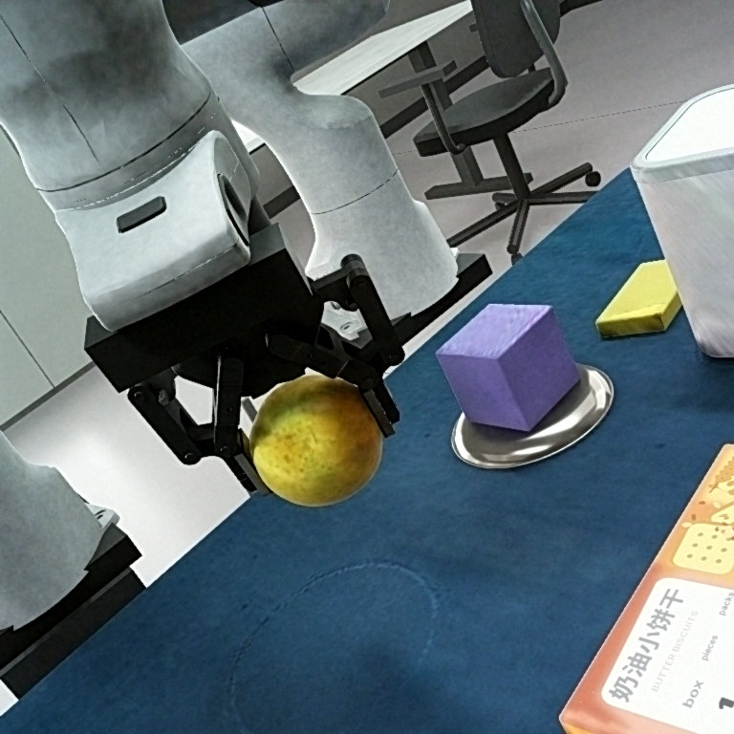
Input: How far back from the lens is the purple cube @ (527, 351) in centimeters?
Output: 66.6 centimetres.
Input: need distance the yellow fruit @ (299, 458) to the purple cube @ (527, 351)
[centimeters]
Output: 25.9 centimetres.
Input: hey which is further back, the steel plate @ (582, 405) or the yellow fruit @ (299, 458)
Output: The steel plate.
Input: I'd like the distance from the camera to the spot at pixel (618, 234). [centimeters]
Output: 95.1 centimetres.
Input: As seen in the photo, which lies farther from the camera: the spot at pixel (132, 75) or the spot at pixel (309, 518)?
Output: The spot at pixel (309, 518).
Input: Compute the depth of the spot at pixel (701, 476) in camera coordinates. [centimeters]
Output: 57.1 centimetres.
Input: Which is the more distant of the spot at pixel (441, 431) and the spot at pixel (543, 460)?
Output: The spot at pixel (441, 431).
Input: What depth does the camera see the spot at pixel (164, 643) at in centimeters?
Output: 68.1 centimetres.
